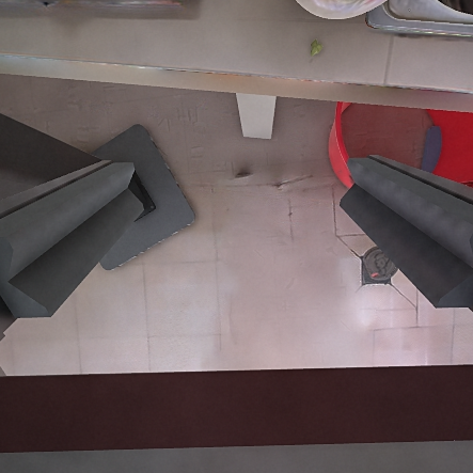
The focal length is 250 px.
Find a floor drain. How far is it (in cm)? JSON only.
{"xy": [381, 262], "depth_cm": 94.9}
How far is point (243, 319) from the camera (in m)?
1.00
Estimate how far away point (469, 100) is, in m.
0.30
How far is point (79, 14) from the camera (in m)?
0.30
